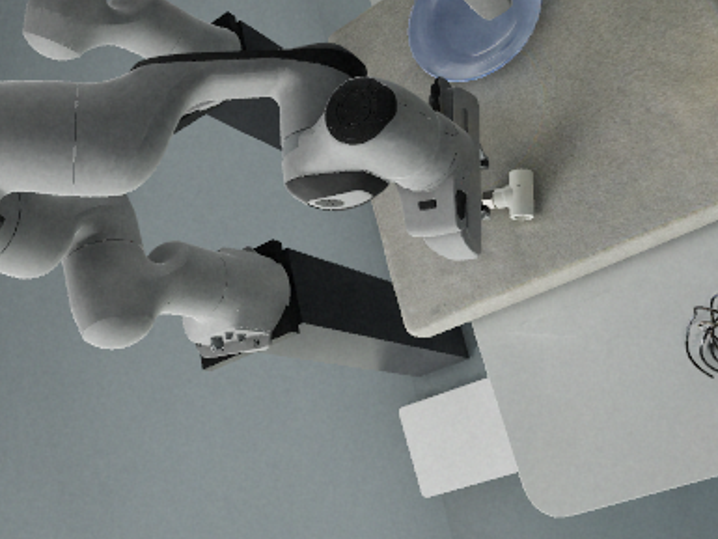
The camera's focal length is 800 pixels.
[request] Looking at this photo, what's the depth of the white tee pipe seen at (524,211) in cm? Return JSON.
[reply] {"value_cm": 100}
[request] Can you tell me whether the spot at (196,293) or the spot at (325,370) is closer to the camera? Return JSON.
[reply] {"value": "spot at (196,293)"}
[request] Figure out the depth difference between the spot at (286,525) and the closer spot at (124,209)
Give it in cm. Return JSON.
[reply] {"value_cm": 97}
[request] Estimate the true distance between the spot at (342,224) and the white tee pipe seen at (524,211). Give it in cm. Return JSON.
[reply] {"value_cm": 118}
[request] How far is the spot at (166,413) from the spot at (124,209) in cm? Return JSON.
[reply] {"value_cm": 139}
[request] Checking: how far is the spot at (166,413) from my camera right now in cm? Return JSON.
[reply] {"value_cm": 237}
